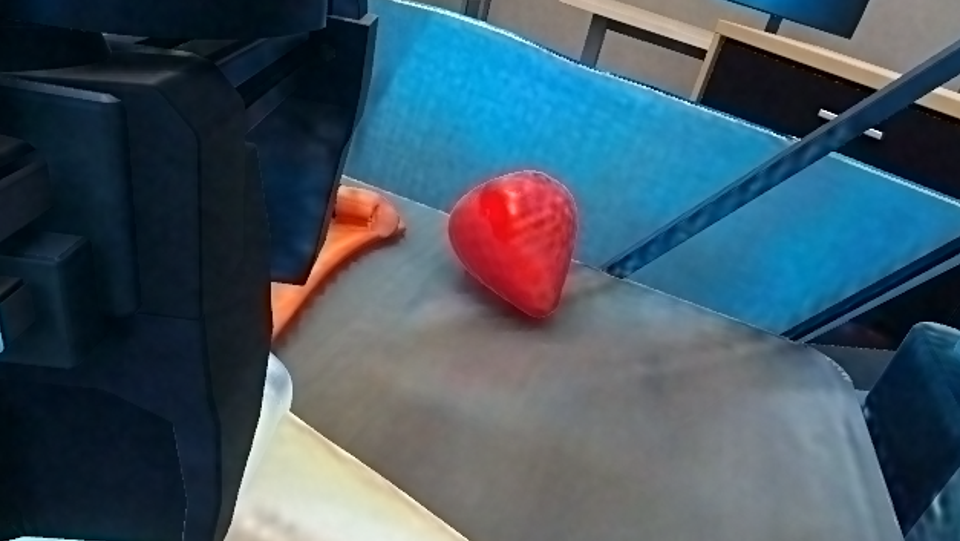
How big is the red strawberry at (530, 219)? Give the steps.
Real span ≈ 3.8 cm
Edge pixels: (486, 286), (556, 181)
Span in pixels = sqrt((556 - 486)^2 + (286 - 181)^2) = 126 px
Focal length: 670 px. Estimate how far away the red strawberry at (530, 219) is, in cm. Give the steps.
Distance from the camera = focal length * real span / span in pixels = 670 * 3.8 / 126 = 20.2 cm
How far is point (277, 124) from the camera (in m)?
0.10
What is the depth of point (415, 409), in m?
0.15
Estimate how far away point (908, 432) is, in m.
0.19
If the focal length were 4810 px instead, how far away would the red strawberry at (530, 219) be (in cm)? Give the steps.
Distance from the camera = focal length * real span / span in pixels = 4810 * 3.8 / 126 = 145.1 cm
